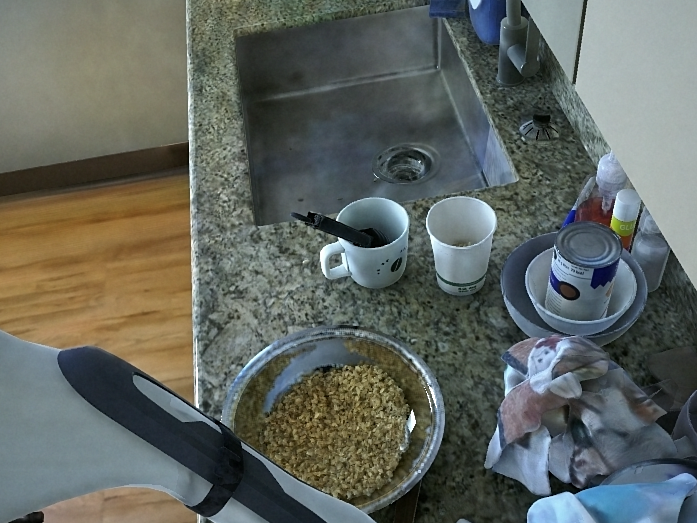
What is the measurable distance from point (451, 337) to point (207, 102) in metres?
0.657

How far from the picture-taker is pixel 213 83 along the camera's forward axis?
4.716 ft

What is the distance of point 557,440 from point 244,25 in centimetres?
107.7

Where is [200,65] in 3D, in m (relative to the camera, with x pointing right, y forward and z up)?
(-0.273, 1.481, 0.361)

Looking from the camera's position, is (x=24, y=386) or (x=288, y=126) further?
(x=288, y=126)

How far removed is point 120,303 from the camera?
2267 millimetres

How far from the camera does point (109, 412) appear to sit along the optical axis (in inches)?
15.18

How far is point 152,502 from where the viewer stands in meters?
1.839

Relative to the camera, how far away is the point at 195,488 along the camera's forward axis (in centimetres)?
40.7

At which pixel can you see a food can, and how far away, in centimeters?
(569, 284), 92.3 centimeters

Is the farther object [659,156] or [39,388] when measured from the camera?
[39,388]

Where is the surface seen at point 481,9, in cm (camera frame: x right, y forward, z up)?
(22.9, 139.1, 43.3)

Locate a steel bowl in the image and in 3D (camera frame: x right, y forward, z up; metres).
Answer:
[255, 404], at (-0.107, 0.919, -0.164)

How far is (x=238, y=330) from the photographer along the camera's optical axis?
1047mm

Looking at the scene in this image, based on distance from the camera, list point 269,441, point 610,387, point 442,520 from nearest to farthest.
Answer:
1. point 610,387
2. point 442,520
3. point 269,441

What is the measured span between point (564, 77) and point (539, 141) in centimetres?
11.4

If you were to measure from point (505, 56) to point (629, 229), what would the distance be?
0.433 meters

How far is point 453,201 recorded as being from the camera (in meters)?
1.027

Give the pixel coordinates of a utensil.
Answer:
(314,219)

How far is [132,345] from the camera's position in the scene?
7.083 feet
